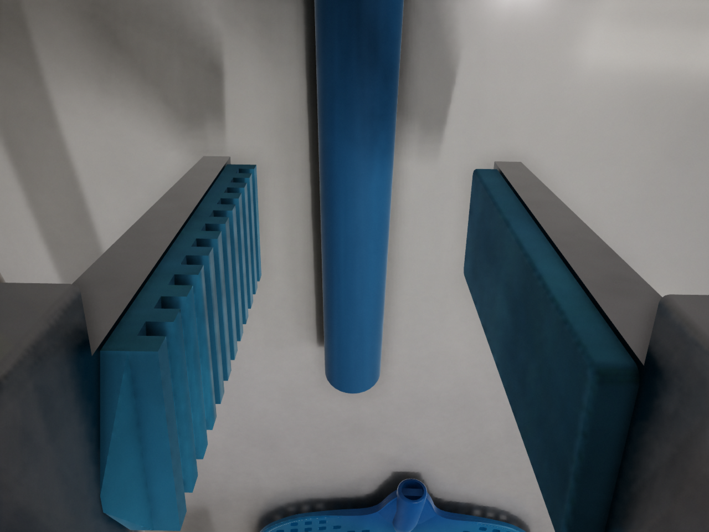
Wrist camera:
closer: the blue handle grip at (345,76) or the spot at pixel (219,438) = blue handle grip at (345,76)
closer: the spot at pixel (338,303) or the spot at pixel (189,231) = spot at pixel (189,231)
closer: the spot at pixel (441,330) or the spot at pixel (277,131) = spot at pixel (277,131)
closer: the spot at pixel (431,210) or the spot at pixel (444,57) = spot at pixel (444,57)
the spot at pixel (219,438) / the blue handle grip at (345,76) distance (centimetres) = 11.6
